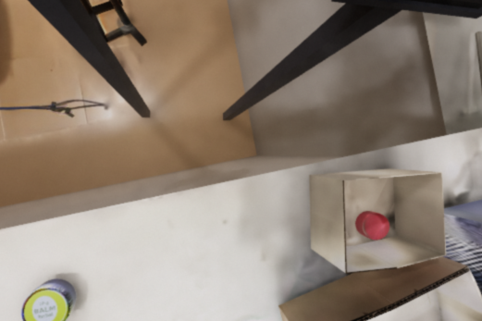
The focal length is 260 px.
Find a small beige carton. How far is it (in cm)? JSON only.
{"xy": [339, 196], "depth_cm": 24.0}
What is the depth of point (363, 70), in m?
0.62
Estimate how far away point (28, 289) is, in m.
0.24
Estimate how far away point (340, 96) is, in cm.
71.5
